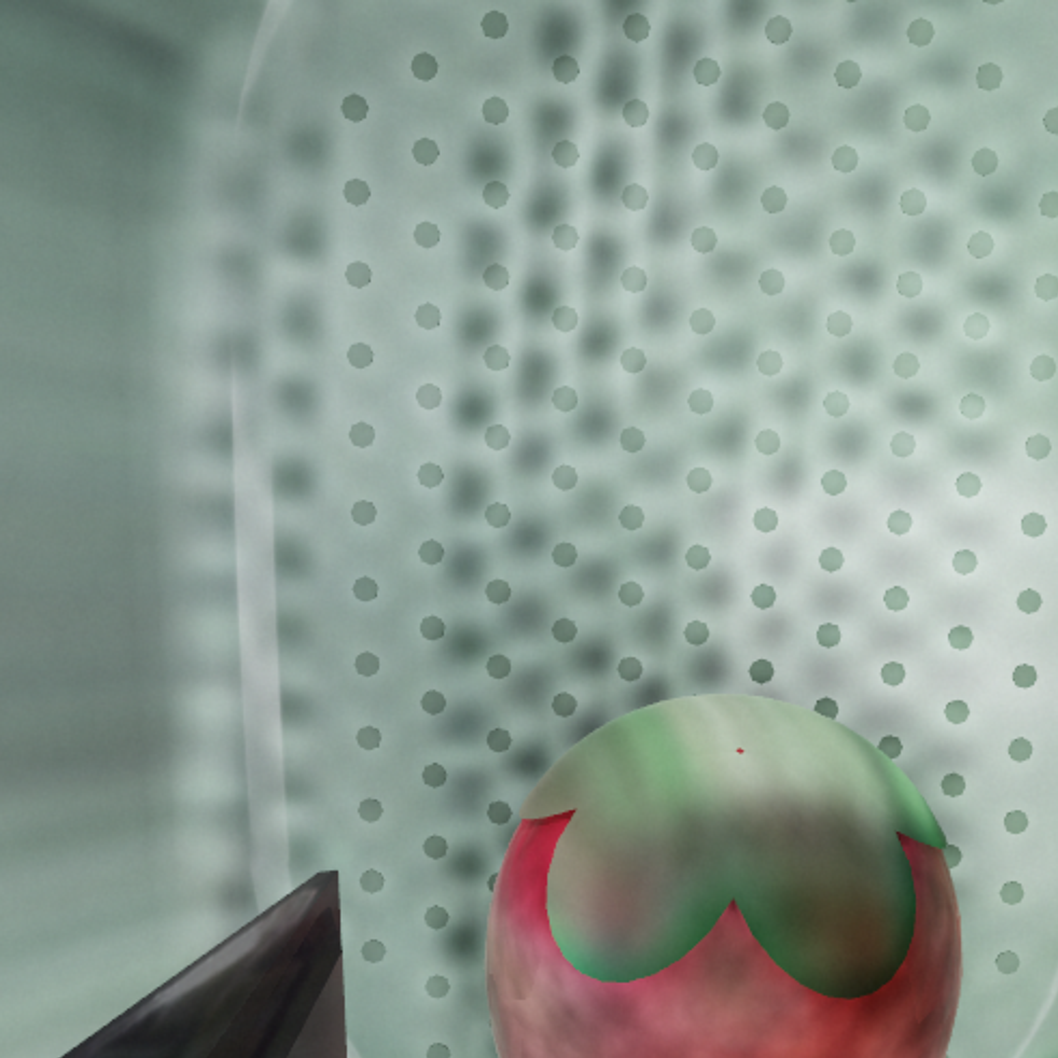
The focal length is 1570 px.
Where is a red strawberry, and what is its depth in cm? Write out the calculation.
Location: (787, 1050)
Opposite edges: (485, 967), (963, 967)
Apparent size = 963 - 485 = 478 px
Real size ≈ 4.6 cm
Depth = focal length · real size / apparent size = 1570 · 4.6 / 478 = 15.1 cm
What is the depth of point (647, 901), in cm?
13.9
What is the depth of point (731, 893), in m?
0.138
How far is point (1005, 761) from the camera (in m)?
0.184
